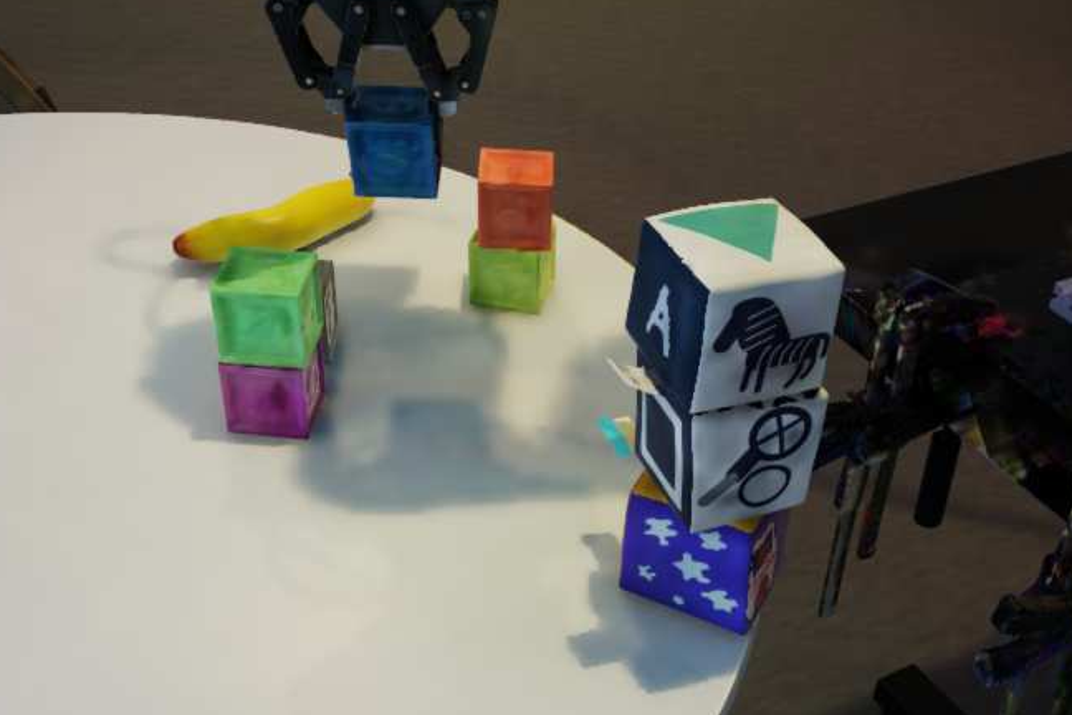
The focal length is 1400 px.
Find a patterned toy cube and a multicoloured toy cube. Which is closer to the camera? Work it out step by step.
Patterned toy cube: pixel (723, 313), depth ≈ 67.6 cm
Multicoloured toy cube: pixel (732, 583), depth ≈ 79.1 cm
Comparison: 67.6 < 79.1
Closer: patterned toy cube
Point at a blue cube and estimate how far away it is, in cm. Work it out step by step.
Location: (382, 149)
Endpoints: (393, 86), (393, 198)
Span in the image = 198 − 86 = 112 px
True span ≈ 7.5 cm
Depth = focal length × true span / span in the image = 1400 × 7.5 / 112 = 93.8 cm
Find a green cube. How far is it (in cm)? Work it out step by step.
Location: (277, 311)
Endpoints: (261, 365), (270, 250)
Span in the image = √((270 − 261)² + (365 − 250)²) = 115 px
True span ≈ 7.4 cm
Depth = focal length × true span / span in the image = 1400 × 7.4 / 115 = 90.1 cm
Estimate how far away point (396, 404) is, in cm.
95.7
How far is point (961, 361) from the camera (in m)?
1.016
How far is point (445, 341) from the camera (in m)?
1.021
